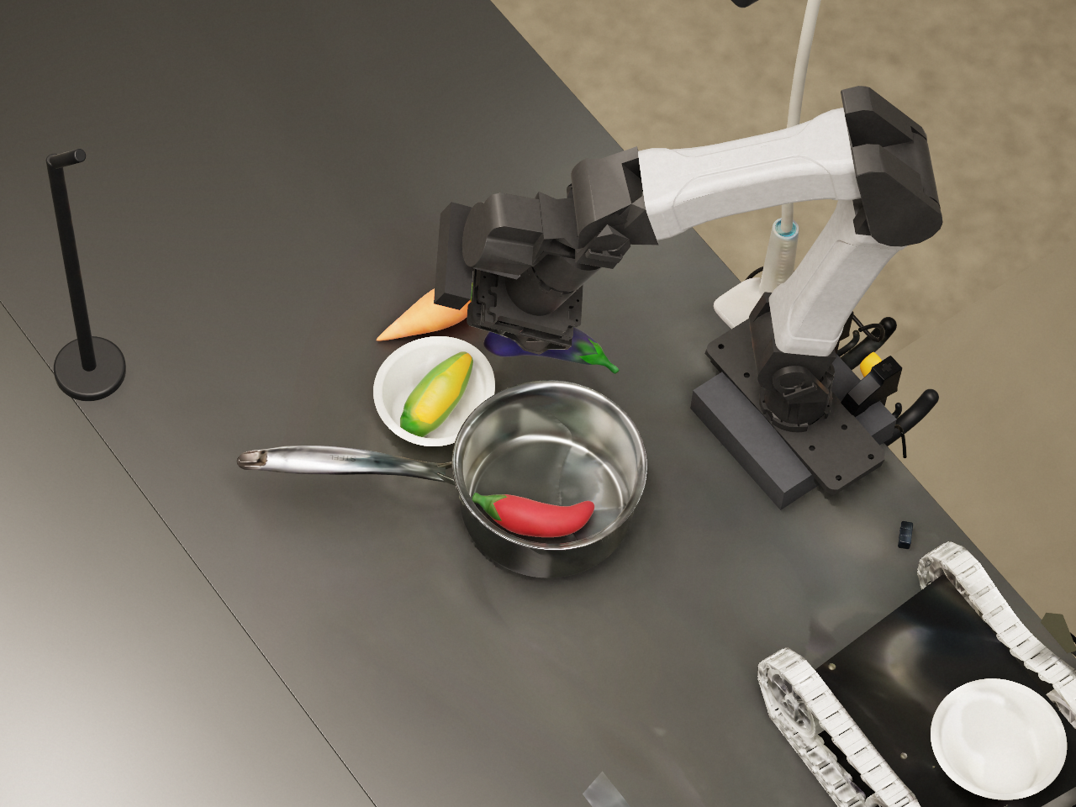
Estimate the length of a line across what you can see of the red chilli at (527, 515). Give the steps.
Actual size ≈ 9.6 cm
Endpoints: (486, 512), (588, 521)
Apparent size = sqrt((588 - 486)^2 + (521 - 512)^2) = 102 px
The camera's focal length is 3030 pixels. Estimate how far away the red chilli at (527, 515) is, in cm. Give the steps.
Depth = focal length * actual size / apparent size = 3030 * 9.6 / 102 = 285.2 cm
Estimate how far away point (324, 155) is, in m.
3.10
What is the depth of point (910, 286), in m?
3.94
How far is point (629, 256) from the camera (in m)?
3.05
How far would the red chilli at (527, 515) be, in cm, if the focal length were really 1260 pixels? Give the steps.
Depth = focal length * actual size / apparent size = 1260 * 9.6 / 102 = 118.6 cm
